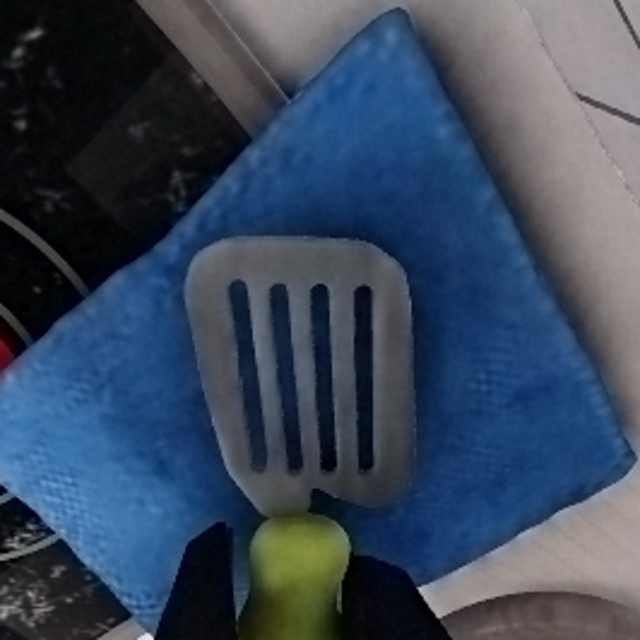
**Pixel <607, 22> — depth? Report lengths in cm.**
Roughly 9.9 cm.

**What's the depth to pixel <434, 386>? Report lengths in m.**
I'd estimate 0.139 m.

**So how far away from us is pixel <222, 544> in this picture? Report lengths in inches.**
About 4.9 in.

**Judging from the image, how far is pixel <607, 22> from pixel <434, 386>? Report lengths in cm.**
Around 6.3 cm.

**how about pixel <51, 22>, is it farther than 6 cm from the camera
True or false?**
True.

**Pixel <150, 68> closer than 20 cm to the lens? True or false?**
True.

